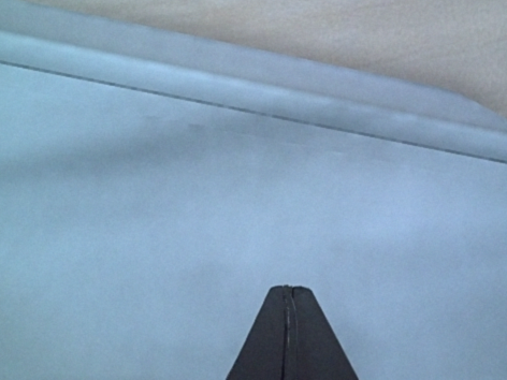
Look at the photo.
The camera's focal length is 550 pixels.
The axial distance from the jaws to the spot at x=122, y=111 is 46 millimetres.
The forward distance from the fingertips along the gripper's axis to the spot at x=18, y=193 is 41 millimetres.
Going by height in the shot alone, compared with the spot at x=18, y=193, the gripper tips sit lower.
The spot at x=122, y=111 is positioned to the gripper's left.
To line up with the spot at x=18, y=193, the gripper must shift left.
